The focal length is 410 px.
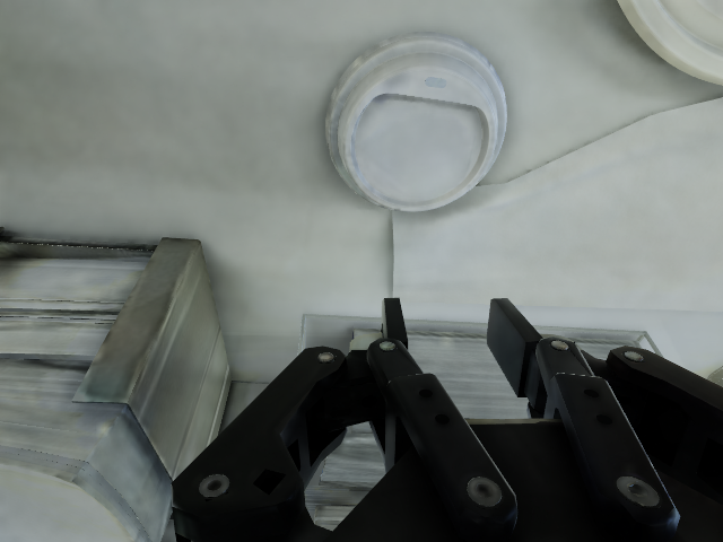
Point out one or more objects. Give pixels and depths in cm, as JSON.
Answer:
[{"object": "white plastic lid", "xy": [402, 95], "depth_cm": 18.7}, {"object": "metal napkin holder", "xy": [165, 376], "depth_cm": 21.7}]

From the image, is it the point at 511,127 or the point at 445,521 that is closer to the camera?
the point at 445,521

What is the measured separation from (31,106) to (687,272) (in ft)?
1.31

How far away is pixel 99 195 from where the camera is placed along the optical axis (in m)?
0.24

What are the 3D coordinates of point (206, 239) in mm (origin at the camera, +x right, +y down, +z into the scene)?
(-98, -20, 259)

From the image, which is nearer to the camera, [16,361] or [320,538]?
[320,538]

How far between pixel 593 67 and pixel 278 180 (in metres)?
0.17

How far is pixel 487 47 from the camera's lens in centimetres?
18.6

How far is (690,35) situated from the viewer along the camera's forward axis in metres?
0.17

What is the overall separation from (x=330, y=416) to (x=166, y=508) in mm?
211

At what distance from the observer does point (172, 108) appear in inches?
7.97

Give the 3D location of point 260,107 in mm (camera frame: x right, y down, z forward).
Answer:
(-50, -81, 203)

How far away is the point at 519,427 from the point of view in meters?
0.09

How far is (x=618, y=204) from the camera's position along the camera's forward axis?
0.800ft

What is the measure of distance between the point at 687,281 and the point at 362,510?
0.32m

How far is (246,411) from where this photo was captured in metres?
0.09

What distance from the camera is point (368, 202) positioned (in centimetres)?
24.2

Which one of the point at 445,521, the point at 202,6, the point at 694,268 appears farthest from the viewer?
the point at 694,268
